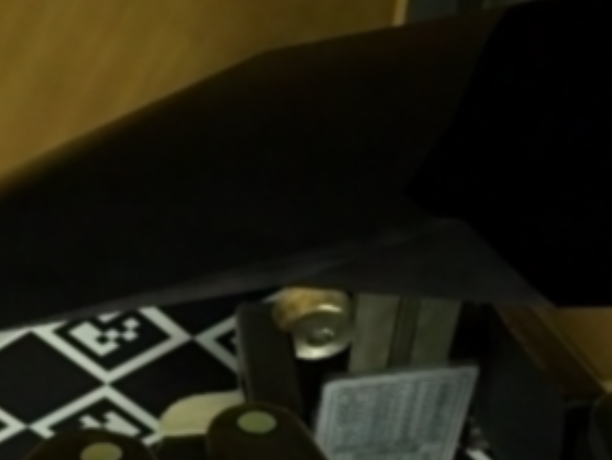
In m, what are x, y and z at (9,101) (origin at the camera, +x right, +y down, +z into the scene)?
(-0.044, -0.019, 0.159)

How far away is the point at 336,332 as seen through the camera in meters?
0.159

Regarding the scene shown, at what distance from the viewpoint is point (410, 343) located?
16.7 cm

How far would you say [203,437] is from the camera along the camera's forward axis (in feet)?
0.438

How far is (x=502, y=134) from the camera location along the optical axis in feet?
0.072

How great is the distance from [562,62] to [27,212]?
13 mm

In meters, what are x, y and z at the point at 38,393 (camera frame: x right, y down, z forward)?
(-0.050, 0.030, 0.196)

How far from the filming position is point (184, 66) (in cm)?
15.8

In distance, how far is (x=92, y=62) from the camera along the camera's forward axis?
156 millimetres

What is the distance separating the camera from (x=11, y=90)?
6.19 inches

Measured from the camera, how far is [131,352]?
19.1 centimetres

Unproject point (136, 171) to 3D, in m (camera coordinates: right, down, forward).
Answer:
(-0.004, -0.001, 0.023)

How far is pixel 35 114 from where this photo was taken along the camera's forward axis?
0.527 ft
